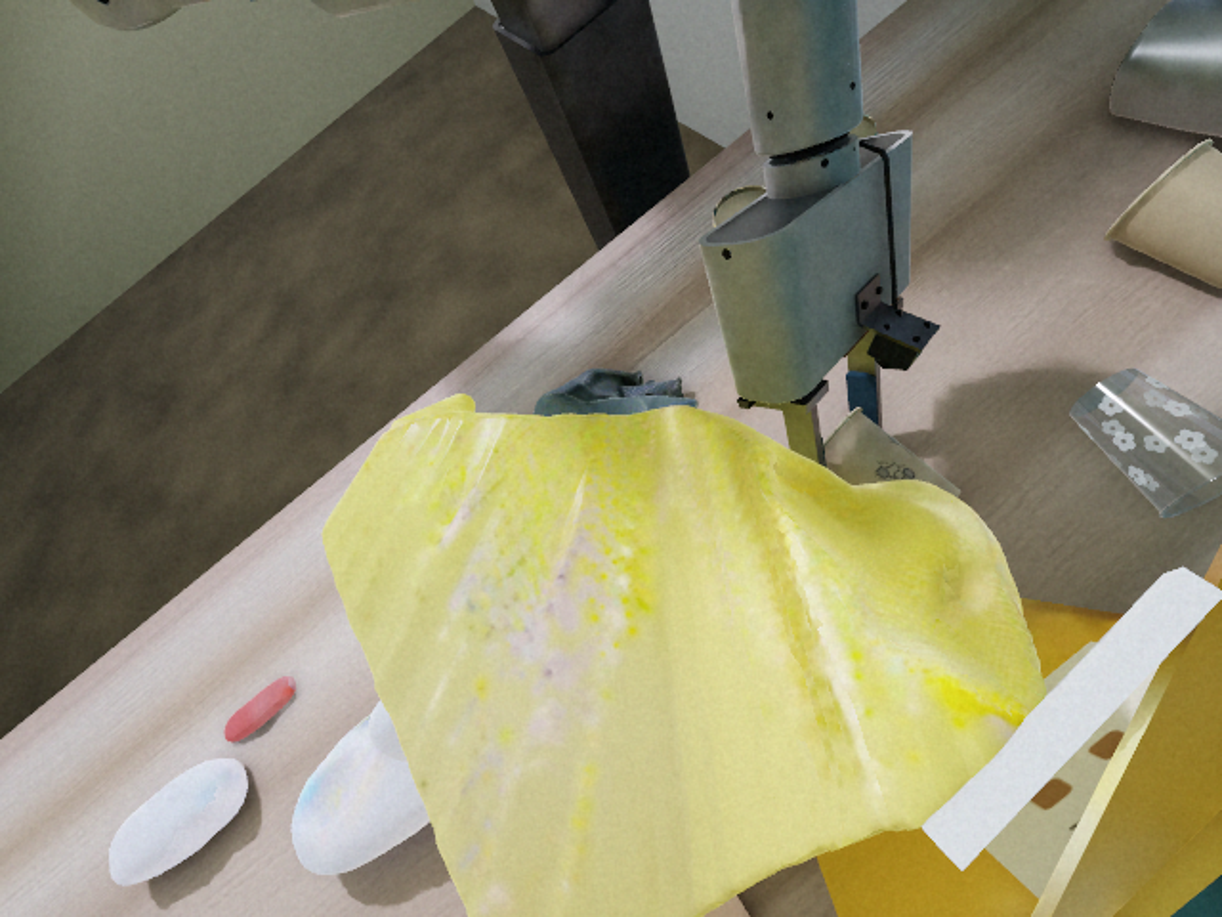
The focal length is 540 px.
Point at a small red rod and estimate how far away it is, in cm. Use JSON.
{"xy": [268, 696], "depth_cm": 49.3}
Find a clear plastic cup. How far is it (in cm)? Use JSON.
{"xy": [1169, 472], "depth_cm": 31.0}
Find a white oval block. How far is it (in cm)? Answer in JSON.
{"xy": [140, 849], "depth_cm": 43.5}
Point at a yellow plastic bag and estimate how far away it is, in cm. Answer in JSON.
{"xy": [797, 627], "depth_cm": 16.3}
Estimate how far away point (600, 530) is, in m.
0.224
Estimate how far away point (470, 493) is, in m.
0.243
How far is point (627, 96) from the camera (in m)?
0.643
